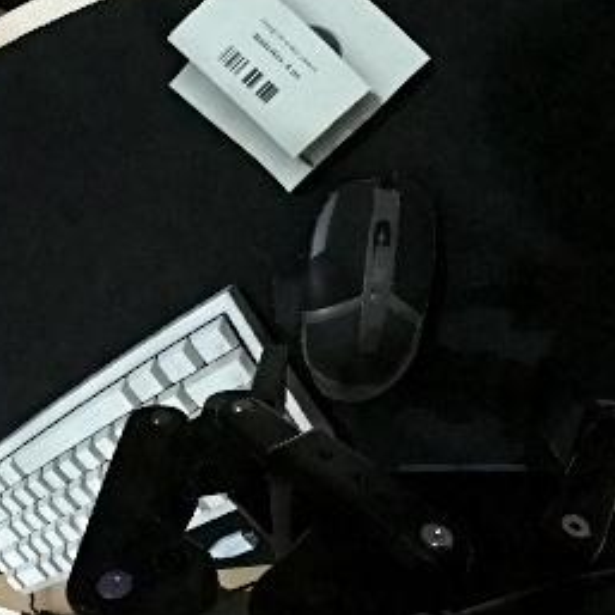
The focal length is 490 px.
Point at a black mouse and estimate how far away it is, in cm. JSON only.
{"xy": [352, 257], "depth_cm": 22.4}
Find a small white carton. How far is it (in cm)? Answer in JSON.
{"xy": [302, 108], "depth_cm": 19.9}
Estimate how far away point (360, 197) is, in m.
0.23
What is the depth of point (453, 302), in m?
0.27
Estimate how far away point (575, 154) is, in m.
0.24
